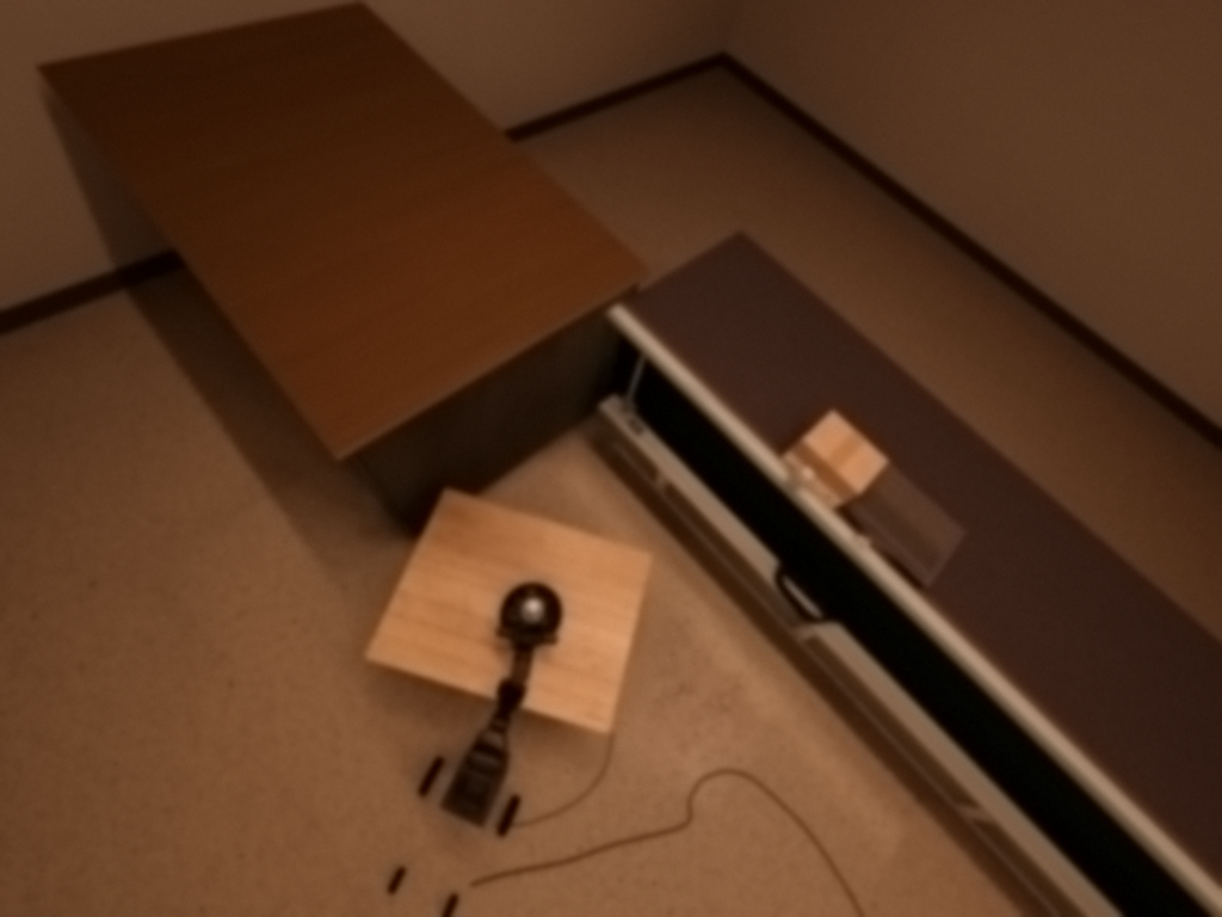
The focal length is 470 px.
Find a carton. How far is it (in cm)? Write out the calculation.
Location: (855, 460)
Edge pixels: (806, 433), (863, 489)
Span in pixels = sqrt((863 - 806)^2 + (489 - 433)^2) = 80 px
Real span ≈ 23.1 cm
Depth = focal length * real span / span in pixels = 470 * 23.1 / 80 = 135.7 cm
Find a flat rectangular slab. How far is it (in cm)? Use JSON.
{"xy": [912, 545], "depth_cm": 146.8}
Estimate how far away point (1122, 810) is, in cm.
129.9
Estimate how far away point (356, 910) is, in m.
1.57
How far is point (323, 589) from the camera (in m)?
1.94
